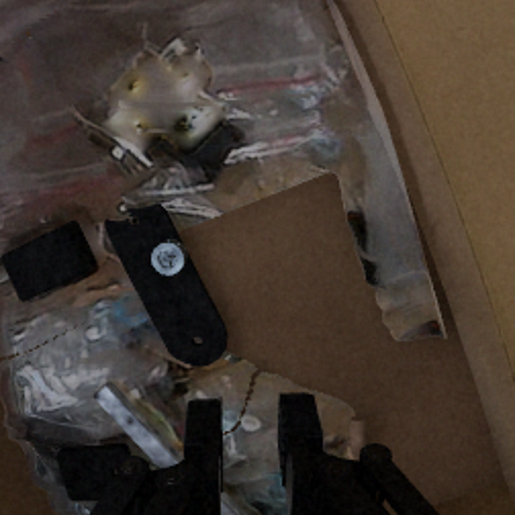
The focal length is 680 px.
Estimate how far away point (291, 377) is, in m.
0.323
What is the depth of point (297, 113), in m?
0.289
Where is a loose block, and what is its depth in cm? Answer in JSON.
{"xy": [35, 258], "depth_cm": 29.7}
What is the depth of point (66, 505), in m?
0.317
